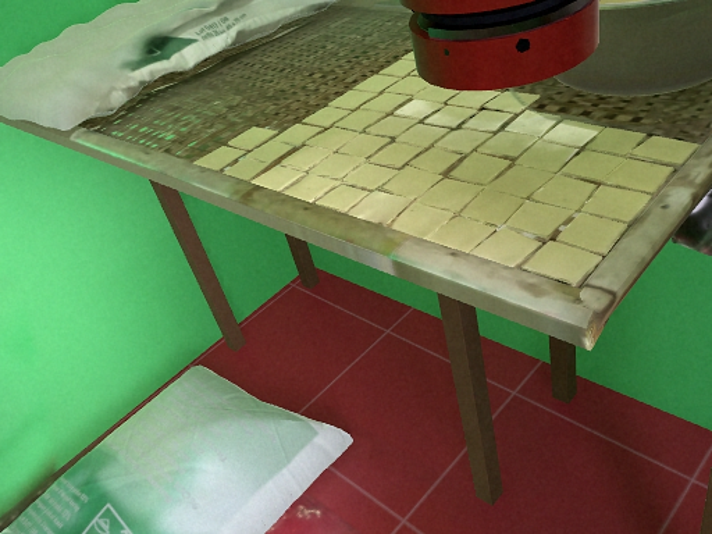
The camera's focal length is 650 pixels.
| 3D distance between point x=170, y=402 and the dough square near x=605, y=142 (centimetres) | 111.3 |
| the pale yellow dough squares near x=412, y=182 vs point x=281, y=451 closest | pale yellow dough squares near x=412, y=182 |
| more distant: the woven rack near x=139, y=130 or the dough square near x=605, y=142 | woven rack |
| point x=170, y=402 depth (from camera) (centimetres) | 143.6 |
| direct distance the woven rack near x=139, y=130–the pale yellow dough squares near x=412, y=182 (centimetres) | 48.5 |
